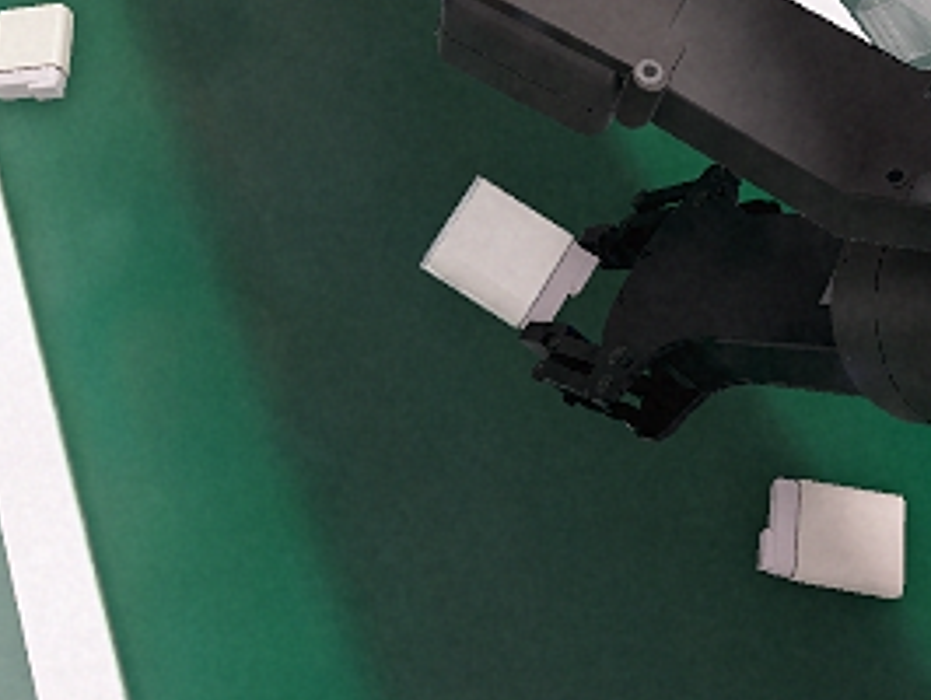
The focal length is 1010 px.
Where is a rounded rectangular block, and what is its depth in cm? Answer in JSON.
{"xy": [474, 246], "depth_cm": 37.4}
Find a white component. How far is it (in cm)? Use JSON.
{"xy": [579, 260], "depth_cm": 37.9}
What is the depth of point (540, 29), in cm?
19.7
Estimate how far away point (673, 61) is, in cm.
19.3
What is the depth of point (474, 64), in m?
0.214
